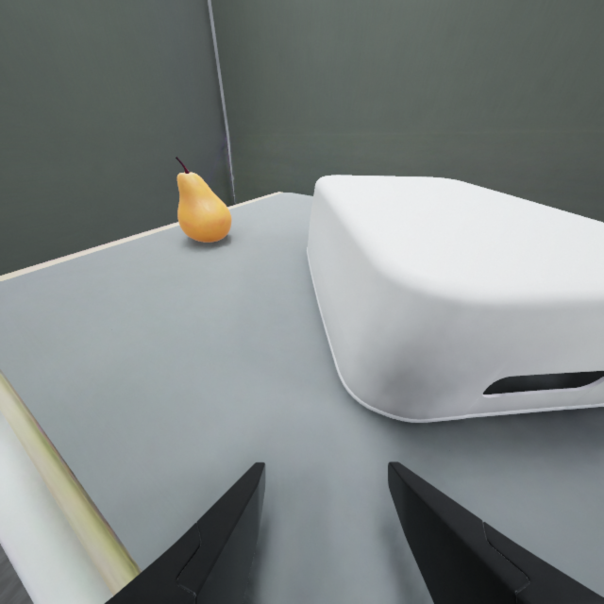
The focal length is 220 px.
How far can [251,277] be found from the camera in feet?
0.86

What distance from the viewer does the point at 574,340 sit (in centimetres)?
10.3

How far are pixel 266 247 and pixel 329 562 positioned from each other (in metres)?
0.31

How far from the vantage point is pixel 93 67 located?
32.35 inches

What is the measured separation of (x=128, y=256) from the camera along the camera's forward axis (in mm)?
298

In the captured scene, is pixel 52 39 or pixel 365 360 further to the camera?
pixel 52 39

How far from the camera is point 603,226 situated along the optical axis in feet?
0.50

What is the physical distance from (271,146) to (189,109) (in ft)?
1.45

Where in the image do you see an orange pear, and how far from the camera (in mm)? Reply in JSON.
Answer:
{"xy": [196, 202], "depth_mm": 295}

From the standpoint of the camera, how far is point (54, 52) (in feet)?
2.41

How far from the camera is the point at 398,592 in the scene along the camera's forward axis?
0.276 feet

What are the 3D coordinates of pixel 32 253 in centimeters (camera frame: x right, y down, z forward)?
(-99.8, -18.0, 82.8)

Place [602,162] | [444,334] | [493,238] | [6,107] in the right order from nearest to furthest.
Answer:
[444,334] → [493,238] → [6,107] → [602,162]

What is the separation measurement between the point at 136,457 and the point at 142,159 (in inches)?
53.43

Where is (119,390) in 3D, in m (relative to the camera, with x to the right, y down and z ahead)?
(-0.119, 0.058, 0.146)

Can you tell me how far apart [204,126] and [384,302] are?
5.301ft

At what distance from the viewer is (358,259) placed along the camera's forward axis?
0.433 feet

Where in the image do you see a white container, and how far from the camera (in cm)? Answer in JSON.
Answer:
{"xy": [472, 258], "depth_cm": 10.7}

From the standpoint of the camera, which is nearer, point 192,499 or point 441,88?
point 192,499
